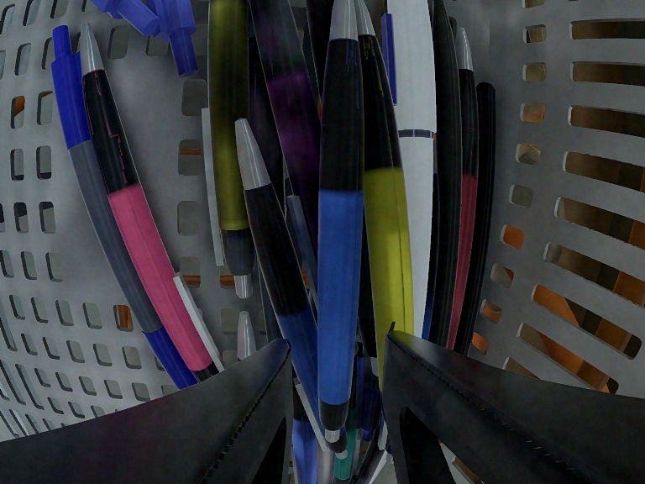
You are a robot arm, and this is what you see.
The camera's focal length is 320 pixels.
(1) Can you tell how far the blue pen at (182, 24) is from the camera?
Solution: about 6.2 centimeters
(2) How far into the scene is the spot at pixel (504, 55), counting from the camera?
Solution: about 8.9 centimeters
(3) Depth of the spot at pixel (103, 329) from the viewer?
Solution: about 9.7 centimeters
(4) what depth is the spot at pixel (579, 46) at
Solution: about 6.2 centimeters
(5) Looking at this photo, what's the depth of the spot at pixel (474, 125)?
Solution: about 9.2 centimeters
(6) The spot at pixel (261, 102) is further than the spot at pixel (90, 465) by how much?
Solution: about 6.5 centimeters
